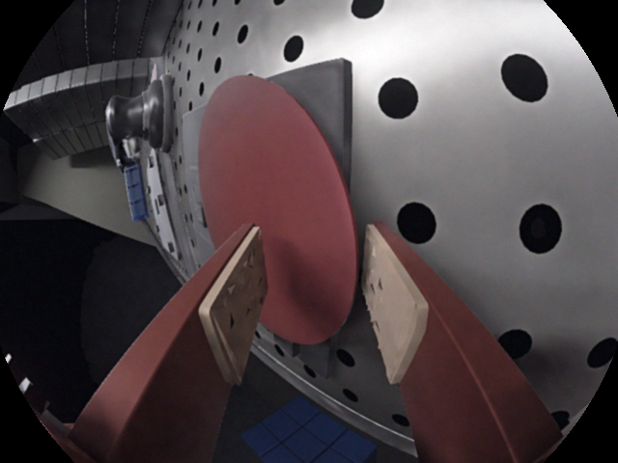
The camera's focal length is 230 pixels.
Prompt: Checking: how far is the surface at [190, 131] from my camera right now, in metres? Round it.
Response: 0.16 meters

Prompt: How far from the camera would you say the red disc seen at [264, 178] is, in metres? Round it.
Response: 0.08 meters

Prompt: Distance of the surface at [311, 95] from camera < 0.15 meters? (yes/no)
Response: yes

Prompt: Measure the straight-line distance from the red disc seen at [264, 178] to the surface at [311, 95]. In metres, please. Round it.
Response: 0.03 meters

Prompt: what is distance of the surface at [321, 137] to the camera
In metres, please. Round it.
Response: 0.05 meters

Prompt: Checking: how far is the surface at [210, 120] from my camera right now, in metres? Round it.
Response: 0.10 meters

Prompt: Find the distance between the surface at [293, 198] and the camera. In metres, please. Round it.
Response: 0.07 meters

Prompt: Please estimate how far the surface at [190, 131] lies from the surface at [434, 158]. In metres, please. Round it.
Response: 0.18 meters

